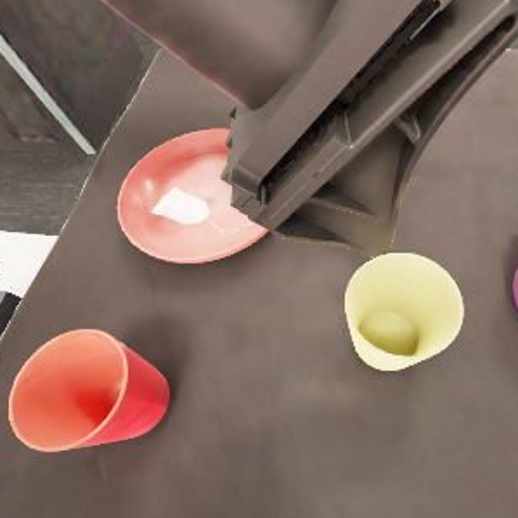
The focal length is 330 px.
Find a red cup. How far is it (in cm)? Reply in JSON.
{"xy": [75, 406], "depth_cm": 25.4}
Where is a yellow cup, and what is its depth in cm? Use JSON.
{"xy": [407, 288], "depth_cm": 26.2}
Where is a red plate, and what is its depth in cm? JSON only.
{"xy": [189, 156], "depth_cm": 40.0}
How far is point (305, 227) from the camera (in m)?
0.15
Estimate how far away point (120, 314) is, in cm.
32.5
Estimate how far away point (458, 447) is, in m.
0.26
